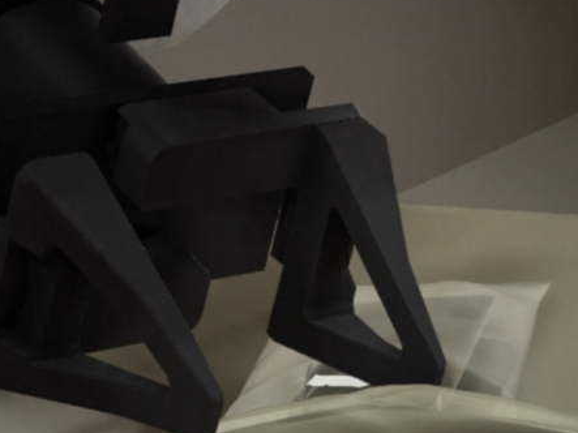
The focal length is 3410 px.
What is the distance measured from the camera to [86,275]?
85.6 cm

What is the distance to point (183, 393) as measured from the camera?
0.845 m

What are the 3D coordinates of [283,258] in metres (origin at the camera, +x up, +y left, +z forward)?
(-0.012, 0.001, 0.934)

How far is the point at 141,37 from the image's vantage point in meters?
0.911

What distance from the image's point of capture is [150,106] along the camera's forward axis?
903 mm

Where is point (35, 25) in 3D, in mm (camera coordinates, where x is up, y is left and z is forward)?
(52, 69, 936)

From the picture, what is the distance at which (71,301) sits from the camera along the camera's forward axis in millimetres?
878

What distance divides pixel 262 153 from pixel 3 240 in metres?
0.079

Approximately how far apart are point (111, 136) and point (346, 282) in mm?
81

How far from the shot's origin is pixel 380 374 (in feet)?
2.950

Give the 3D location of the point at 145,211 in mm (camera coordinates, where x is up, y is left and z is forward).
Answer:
(1, 39, 928)

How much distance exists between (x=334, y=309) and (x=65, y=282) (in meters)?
0.093

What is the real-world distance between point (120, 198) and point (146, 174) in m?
0.034

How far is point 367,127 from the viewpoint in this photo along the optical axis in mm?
918

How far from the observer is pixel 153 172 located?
34.99 inches

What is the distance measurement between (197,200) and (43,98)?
5.2 centimetres

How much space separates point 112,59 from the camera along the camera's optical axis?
3.041 feet
